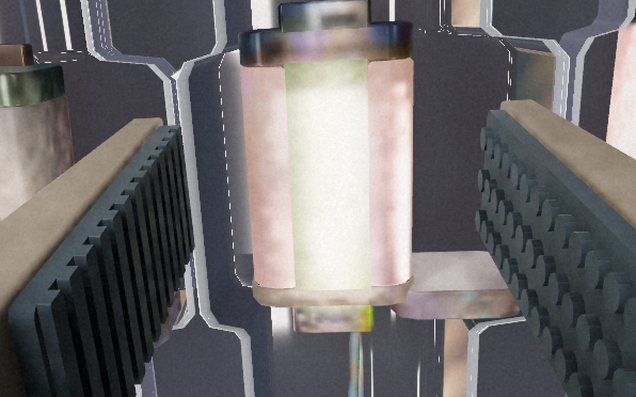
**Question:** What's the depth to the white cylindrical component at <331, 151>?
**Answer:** 99 millimetres

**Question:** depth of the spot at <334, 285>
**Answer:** 104 millimetres

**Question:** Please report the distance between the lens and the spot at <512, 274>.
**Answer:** 84 millimetres

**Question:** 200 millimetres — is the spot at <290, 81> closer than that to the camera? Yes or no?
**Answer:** Yes

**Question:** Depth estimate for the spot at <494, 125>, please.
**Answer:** 94 millimetres

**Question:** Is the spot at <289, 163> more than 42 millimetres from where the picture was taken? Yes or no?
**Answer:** Yes

